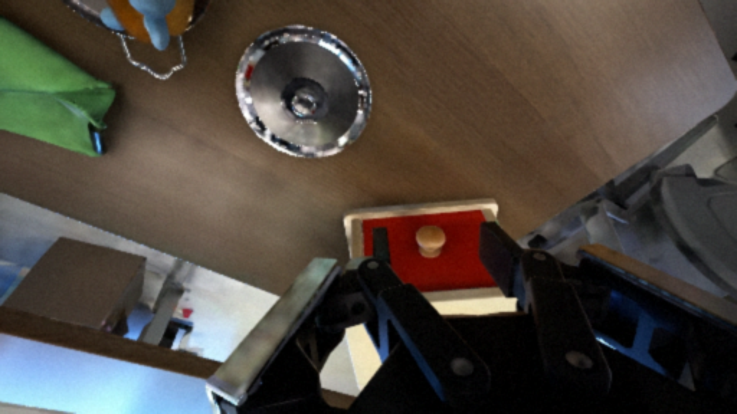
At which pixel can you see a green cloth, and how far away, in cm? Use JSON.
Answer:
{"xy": [66, 115], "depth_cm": 23.5}

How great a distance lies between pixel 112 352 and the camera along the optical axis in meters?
0.23

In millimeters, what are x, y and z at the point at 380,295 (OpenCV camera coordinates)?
(4, 27, 99)

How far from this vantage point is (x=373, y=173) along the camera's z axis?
11.18 inches

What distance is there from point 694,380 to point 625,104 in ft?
0.79

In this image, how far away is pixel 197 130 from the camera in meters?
0.25

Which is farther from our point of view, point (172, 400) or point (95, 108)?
point (172, 400)

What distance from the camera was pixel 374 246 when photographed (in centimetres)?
14.4

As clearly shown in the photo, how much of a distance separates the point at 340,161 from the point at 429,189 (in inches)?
3.43

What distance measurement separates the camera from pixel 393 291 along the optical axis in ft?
0.32

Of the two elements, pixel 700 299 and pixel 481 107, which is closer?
pixel 700 299

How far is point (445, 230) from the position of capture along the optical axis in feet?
0.93

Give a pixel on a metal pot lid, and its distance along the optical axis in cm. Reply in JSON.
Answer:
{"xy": [327, 84], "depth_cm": 22.8}

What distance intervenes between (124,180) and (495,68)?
320 mm

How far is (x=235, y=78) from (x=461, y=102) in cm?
16.7

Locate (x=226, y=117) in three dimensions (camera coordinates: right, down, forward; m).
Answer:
(-0.109, -0.069, 0.246)

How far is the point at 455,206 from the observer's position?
301mm

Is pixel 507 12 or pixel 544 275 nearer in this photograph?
pixel 544 275

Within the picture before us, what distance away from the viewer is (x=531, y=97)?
0.24 meters
